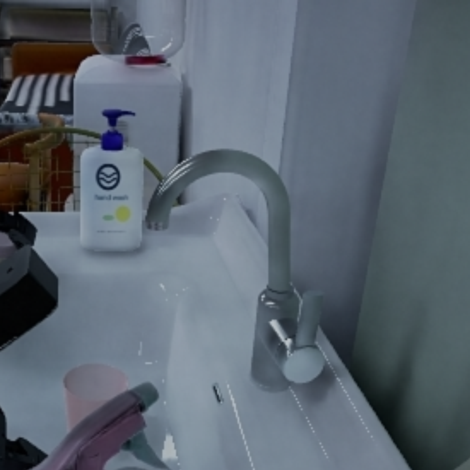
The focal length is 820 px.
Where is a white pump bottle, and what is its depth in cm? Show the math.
Location: (122, 183)
Endpoints: (111, 150), (111, 251)
Apparent size = 251 - 150 = 101 px
Actual size ≈ 15.4 cm
Distance = focal length × actual size / apparent size = 820 × 15.4 / 101 = 125.0 cm
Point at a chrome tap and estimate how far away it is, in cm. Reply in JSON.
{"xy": [264, 370], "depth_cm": 89.2}
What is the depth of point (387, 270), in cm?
104.0
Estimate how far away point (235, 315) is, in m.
1.065
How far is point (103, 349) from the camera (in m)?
1.168
